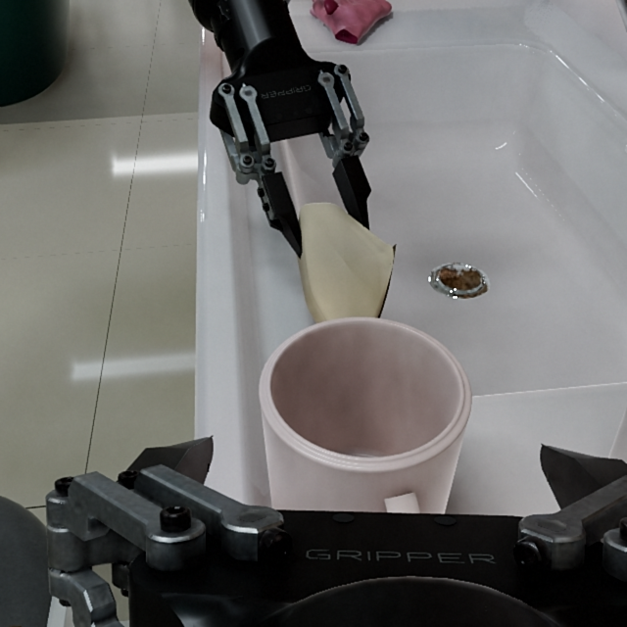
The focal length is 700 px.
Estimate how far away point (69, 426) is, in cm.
139.3
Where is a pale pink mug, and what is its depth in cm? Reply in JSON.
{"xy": [339, 405], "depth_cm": 33.2}
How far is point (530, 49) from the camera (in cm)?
83.9
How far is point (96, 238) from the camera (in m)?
1.913
